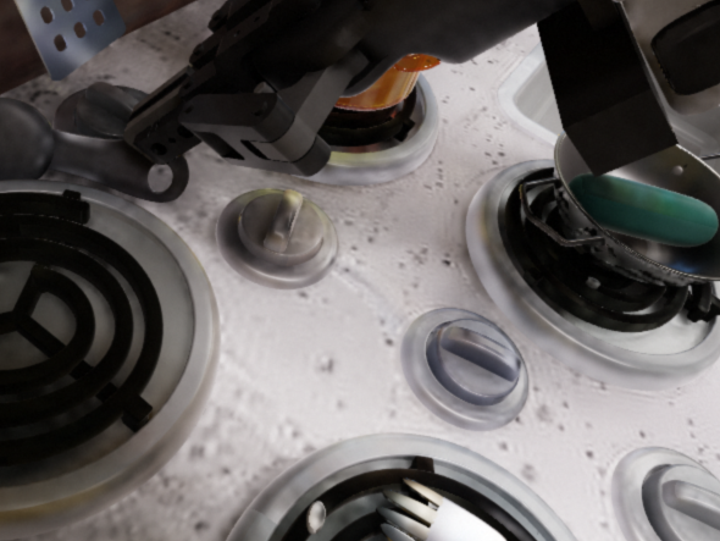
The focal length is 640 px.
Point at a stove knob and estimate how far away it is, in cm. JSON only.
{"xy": [496, 371], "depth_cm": 24.8}
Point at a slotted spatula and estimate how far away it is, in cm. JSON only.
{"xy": [49, 54], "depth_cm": 22.0}
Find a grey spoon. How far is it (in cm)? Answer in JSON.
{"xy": [29, 149], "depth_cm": 25.7}
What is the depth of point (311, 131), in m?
0.18
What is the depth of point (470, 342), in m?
0.25
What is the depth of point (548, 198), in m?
0.32
